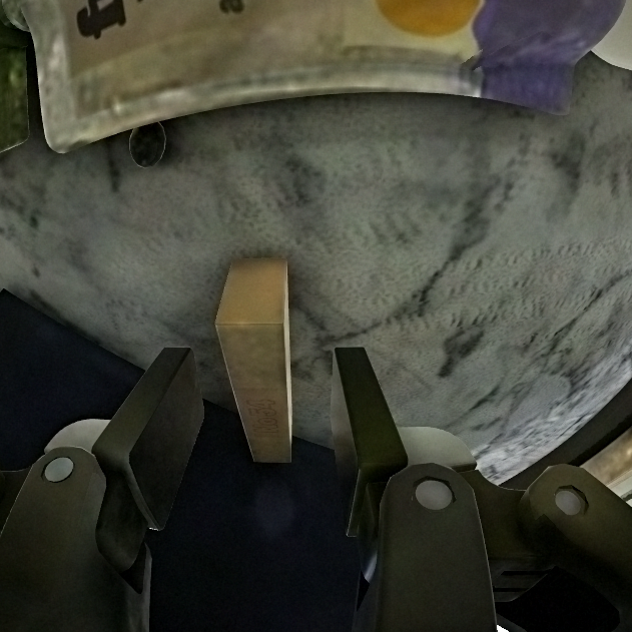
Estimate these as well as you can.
Q1. please estimate depth for the wooden block at (258, 304)
(Unit: millimetres) Spell it out.
A1. Seventy-one millimetres.

Q2. the depth at the dark bean at (147, 145)? (Unit: millimetres) Spell it out.
A2. Fifty-eight millimetres.

Q3. What's the camera depth reading for point (548, 316)? (Unit: millimetres) Spell it out.
A3. One hundred five millimetres.

